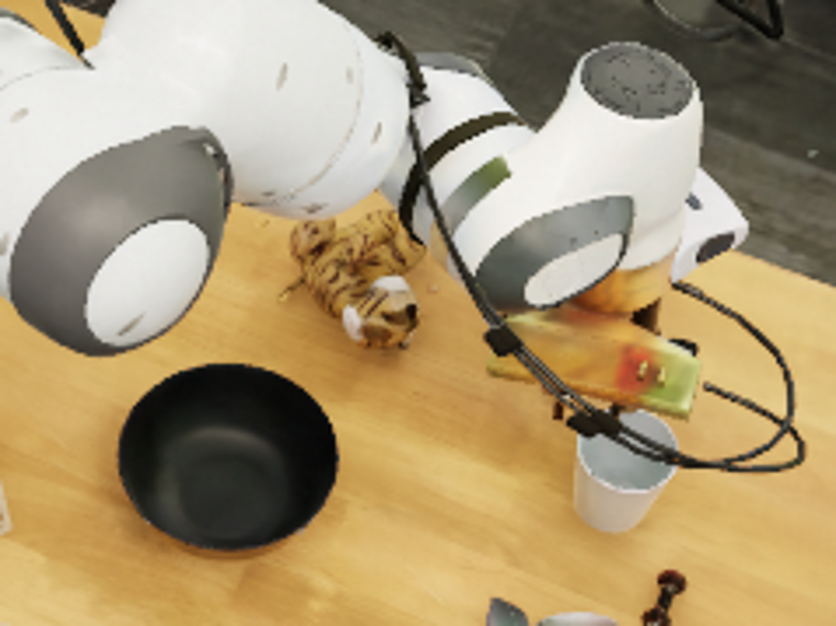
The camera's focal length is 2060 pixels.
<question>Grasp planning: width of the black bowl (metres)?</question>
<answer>0.16 m</answer>
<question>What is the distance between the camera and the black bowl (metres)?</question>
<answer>1.65 m</answer>
